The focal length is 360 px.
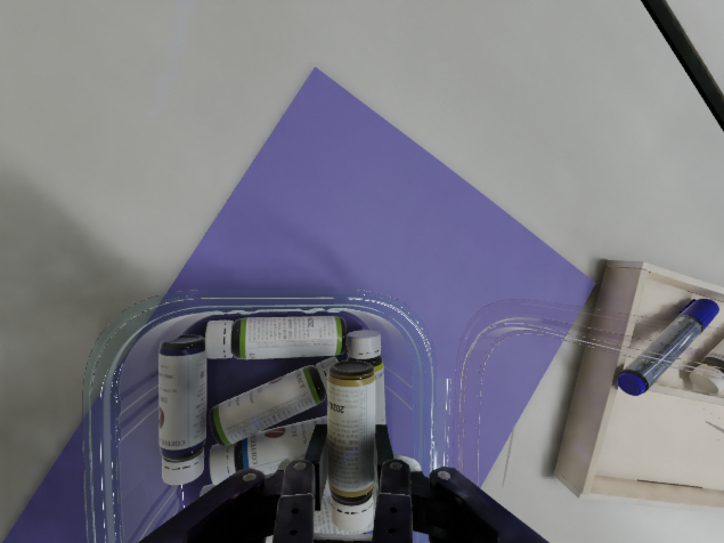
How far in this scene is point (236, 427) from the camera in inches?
7.68

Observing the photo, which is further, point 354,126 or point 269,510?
point 354,126

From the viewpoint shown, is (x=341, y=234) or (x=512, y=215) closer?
(x=341, y=234)

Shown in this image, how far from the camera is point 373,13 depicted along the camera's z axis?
228 mm

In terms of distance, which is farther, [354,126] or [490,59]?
[490,59]

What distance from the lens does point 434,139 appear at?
24.4 cm

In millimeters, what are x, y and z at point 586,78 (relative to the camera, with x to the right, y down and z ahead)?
(171, -147, 271)

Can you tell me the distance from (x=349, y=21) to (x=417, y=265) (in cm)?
16.1

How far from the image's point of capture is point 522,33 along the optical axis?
10.05 inches

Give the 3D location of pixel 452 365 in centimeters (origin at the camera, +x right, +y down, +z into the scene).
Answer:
(6.5, 6.8, 25.6)

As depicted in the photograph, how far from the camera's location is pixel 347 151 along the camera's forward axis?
0.746ft

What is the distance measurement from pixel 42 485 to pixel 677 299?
18.52 inches

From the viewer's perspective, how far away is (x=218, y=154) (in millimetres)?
211

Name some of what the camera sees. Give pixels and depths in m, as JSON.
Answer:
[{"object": "green banded bottle", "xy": [277, 405], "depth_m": 0.200}, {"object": "navy banded bottle", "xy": [190, 413], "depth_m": 0.190}, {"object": "white bottle", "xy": [343, 403], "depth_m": 0.166}]

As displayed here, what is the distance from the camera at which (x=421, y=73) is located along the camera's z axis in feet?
0.78

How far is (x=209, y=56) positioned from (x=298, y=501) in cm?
23.0

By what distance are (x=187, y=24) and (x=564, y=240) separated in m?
0.29

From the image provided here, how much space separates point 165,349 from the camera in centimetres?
18.6
